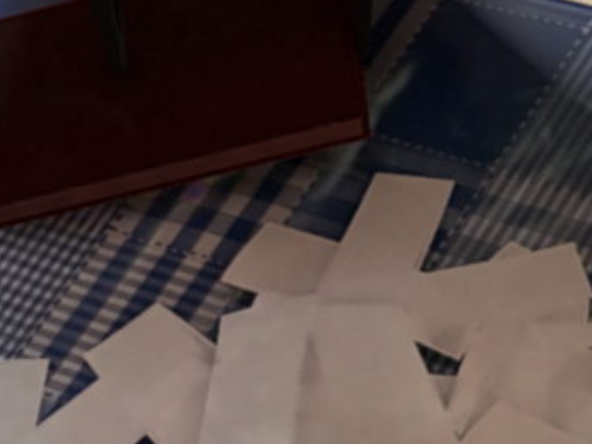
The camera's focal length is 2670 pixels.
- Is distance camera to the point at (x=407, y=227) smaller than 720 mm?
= No
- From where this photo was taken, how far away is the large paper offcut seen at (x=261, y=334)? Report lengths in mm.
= 943
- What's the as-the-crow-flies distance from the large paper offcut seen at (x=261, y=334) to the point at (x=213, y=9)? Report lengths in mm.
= 159
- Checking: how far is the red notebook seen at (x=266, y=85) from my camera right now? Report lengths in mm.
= 1005
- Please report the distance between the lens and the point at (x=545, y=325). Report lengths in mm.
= 927
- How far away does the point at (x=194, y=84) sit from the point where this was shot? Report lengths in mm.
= 1016
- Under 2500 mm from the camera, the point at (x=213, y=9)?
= Yes
